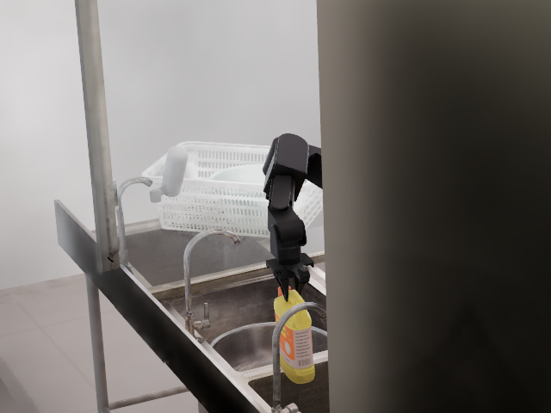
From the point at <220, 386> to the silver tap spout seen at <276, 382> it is 14 cm.
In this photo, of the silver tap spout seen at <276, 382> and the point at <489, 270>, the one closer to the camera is the point at <489, 270>.
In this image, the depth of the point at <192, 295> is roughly 378 cm.
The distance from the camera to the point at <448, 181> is 213 cm.
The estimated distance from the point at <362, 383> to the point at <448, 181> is 55 cm.
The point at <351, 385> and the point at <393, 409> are 14 cm apart.
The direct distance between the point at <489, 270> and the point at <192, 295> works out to 180 cm.
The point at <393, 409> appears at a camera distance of 243 cm.
